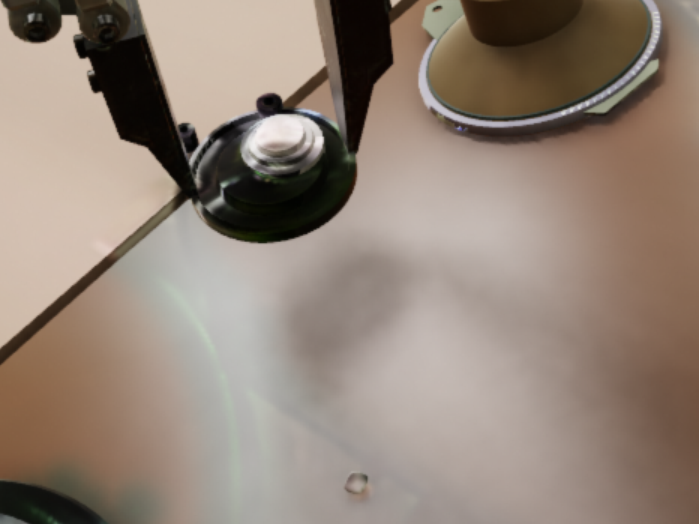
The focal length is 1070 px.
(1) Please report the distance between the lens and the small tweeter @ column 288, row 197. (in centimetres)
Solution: About 26 cm
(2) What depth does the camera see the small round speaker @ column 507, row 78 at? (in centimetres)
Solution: About 29 cm
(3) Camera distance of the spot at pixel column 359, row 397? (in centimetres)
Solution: About 25 cm
